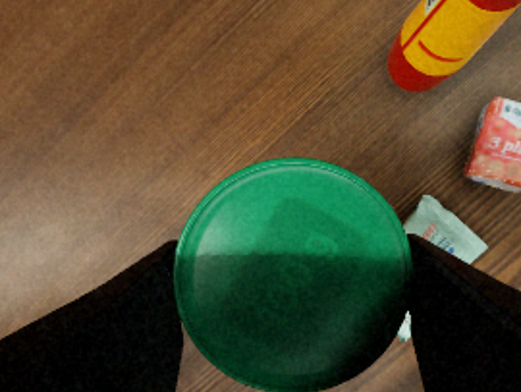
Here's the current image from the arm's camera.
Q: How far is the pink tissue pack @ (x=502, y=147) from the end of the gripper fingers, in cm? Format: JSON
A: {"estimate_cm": 25.6}
